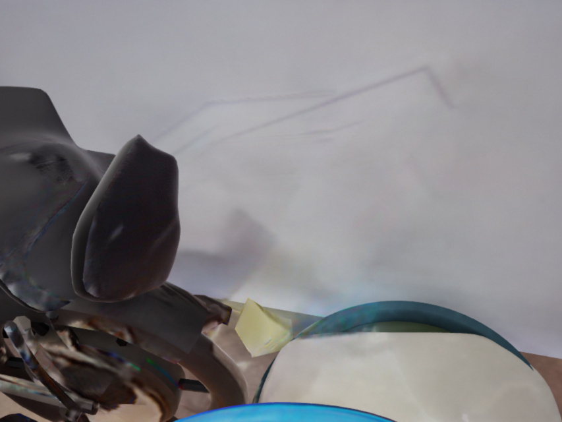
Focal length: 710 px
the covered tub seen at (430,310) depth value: 105.9cm
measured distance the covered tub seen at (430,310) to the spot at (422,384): 14.0cm
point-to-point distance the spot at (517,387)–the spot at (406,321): 19.3cm
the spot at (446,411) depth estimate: 91.5cm
